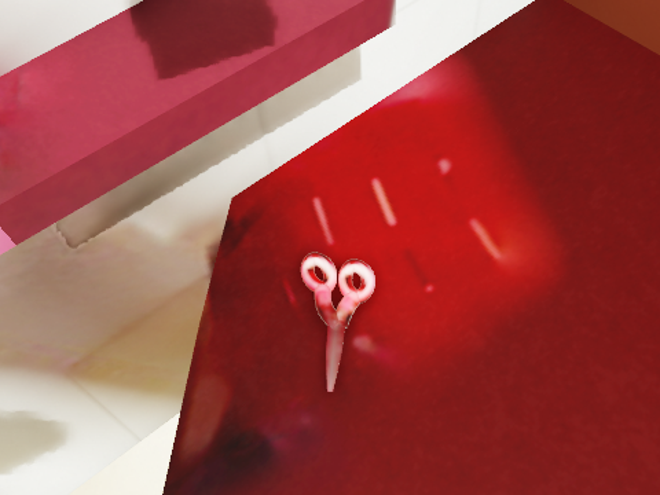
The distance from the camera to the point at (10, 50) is 34.8 centimeters.
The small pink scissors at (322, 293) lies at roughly 49.5 centimeters from the camera.
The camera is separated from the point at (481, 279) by 50.6 centimeters.
